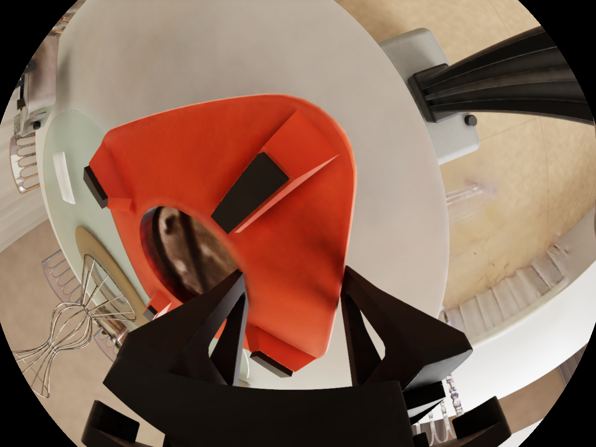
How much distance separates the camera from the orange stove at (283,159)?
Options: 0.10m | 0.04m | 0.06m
0.06m
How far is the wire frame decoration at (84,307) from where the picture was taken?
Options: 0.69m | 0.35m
0.35m
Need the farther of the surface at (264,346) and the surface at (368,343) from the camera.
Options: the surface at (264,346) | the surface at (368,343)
the surface at (264,346)
